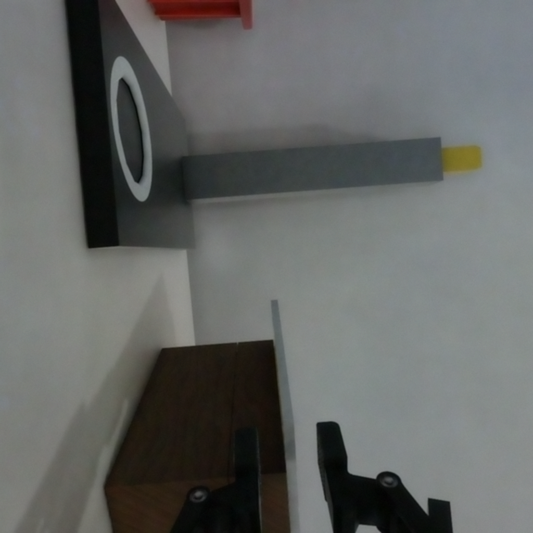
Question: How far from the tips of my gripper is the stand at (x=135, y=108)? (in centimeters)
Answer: 17.0 cm in a straight line.

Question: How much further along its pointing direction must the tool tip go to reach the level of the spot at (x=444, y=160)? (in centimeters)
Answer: The spot at (x=444, y=160) is 21.1 cm ahead.

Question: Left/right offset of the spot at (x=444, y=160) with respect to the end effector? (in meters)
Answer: 0.132 m to the right, approximately.

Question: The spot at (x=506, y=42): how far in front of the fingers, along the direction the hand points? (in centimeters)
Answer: Still 28.6 cm.

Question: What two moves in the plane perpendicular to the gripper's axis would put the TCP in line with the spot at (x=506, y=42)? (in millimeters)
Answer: It's 205 mm to the right and 169 mm up.

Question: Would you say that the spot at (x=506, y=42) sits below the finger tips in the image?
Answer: No.

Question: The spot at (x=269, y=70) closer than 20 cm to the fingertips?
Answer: no

